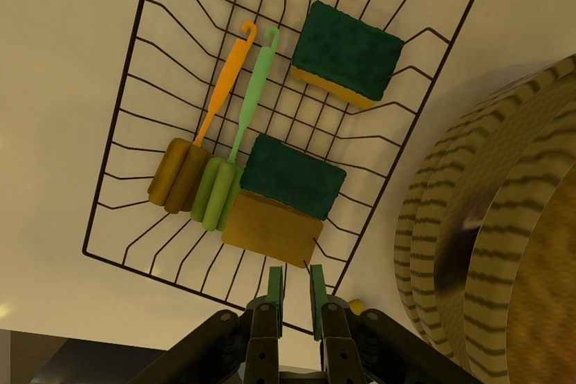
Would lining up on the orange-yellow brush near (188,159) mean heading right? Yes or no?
no
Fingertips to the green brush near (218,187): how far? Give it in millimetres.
around 133 mm
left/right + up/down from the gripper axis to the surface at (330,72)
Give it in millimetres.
right: 40 mm / up: 179 mm
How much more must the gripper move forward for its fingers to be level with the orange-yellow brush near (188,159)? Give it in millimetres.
around 92 mm
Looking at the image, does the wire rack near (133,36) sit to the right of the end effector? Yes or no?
no
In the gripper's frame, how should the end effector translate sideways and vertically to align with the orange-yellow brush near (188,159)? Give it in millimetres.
left: 115 mm / up: 88 mm
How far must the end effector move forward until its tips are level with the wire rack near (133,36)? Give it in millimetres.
around 58 mm
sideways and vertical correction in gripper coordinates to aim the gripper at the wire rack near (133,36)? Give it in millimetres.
left: 138 mm / up: 192 mm
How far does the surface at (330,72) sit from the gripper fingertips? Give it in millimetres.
around 209 mm
